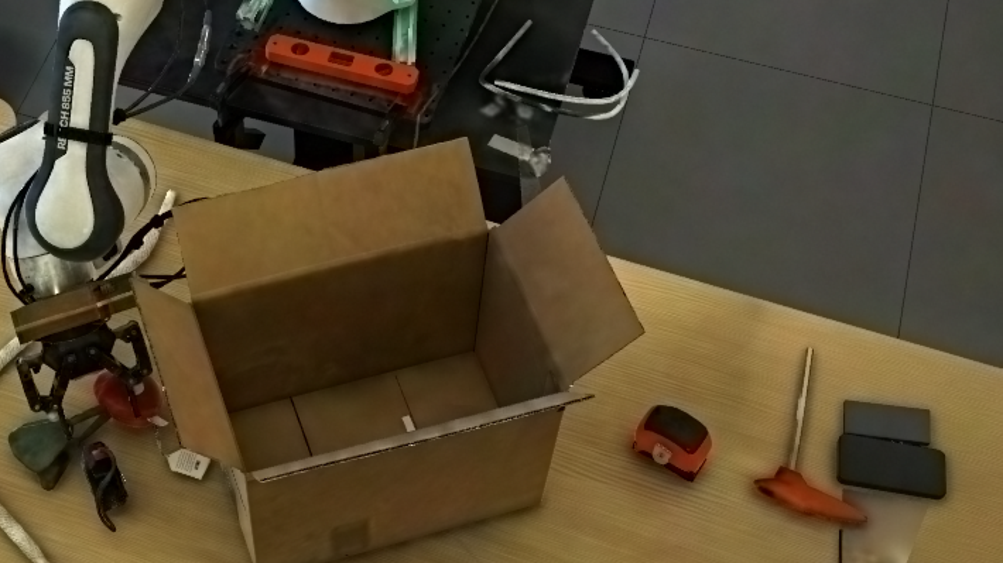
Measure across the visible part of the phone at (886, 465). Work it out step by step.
Actual size ~ 12.1 cm
Edge pixels: (836, 457), (946, 475)
Size in pixels = sqrt((946 - 836)**2 + (475 - 457)**2) = 111 px
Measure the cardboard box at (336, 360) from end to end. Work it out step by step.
Actual size ~ 46.2 cm
Edge pixels: (168, 407), (619, 282)
Size in pixels = sqrt((619 - 168)**2 + (407 - 282)**2) = 468 px
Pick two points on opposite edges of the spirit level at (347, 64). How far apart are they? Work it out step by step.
Actual size ~ 20.5 cm
Edge pixels: (265, 45), (416, 81)
Size in pixels = sqrt((416 - 265)**2 + (81 - 45)**2) = 155 px
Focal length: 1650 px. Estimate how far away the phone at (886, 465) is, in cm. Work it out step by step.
Depth = focal length * actual size / size in pixels = 1650 * 12.1 / 111 = 179.9 cm
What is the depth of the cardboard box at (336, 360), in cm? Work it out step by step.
Depth = focal length * actual size / size in pixels = 1650 * 46.2 / 468 = 162.9 cm
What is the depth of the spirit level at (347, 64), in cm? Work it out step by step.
Depth = focal length * actual size / size in pixels = 1650 * 20.5 / 155 = 218.2 cm
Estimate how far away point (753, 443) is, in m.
1.89
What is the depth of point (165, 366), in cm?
158.3
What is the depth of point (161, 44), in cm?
221.8
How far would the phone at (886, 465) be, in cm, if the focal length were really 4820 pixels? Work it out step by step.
Depth = focal length * actual size / size in pixels = 4820 * 12.1 / 111 = 525.4 cm
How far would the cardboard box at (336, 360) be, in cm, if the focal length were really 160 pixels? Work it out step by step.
Depth = focal length * actual size / size in pixels = 160 * 46.2 / 468 = 15.8 cm
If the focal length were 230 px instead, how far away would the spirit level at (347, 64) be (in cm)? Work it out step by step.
Depth = focal length * actual size / size in pixels = 230 * 20.5 / 155 = 30.4 cm
